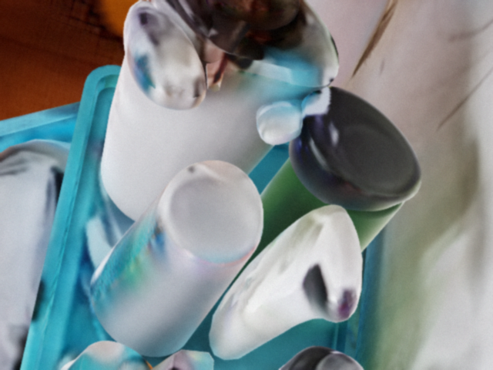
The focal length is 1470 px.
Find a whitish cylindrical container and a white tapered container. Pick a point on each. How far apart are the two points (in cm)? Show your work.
Whitish cylindrical container: pixel (200, 230), depth ≈ 83.7 cm
White tapered container: pixel (316, 284), depth ≈ 81.5 cm
Difference in the image plane ≈ 7.1 cm
Depth difference = 83.7 - 81.5 = 2.2 cm
Total distance = sqrt(difference in the image plane^2 + depth difference^2) = sqrt(7.1^2 + 2.2^2) = 7.4 cm
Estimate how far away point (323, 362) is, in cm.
80.0
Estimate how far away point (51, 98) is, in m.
1.419
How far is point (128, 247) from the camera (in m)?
0.888
